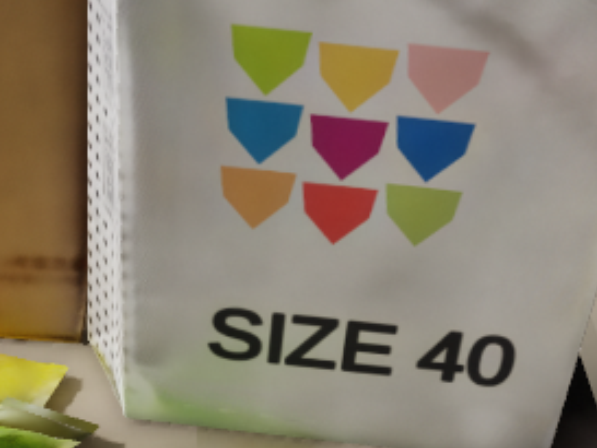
What distance is the point at x=438, y=108 from the camera at?
Answer: Looks like 896 millimetres.
Depth reading at the yellow snack pack at x=22, y=379?
Answer: It's roughly 1054 millimetres from the lens.
Need the closer of the white paper shopping bag at x=414, y=116 and the point at x=326, y=440 to the camera.
Answer: The white paper shopping bag at x=414, y=116 is the nearer one.
